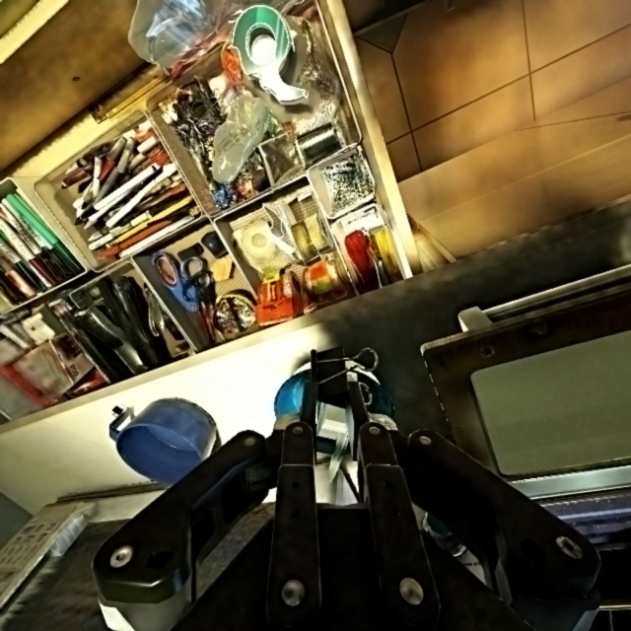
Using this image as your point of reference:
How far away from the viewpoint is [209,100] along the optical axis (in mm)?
361

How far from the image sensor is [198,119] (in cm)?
37.7

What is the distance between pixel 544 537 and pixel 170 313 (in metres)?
0.52

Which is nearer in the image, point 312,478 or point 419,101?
point 312,478

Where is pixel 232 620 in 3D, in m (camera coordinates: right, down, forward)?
(-0.018, 0.066, 0.063)

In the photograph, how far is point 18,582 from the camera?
0.35 m

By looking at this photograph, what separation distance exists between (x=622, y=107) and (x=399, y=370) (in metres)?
0.69

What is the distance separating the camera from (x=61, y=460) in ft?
1.52

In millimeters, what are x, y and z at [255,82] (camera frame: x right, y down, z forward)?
(-67, -263, 329)

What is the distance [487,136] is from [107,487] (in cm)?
135.5

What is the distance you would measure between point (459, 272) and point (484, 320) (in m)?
0.05

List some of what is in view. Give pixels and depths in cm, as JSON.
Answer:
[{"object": "black stapler", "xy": [101, 314], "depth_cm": 50.7}, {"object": "green marker", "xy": [47, 235], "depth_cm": 46.2}, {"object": "blue bowl", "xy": [170, 445], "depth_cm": 40.5}, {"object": "metallic spool", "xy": [318, 149], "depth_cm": 35.6}]

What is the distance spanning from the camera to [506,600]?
0.08m

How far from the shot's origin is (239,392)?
0.35m

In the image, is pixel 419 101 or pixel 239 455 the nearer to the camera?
pixel 239 455

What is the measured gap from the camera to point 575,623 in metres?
0.07

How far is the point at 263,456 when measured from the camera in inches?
4.39

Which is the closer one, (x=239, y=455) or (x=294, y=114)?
(x=239, y=455)
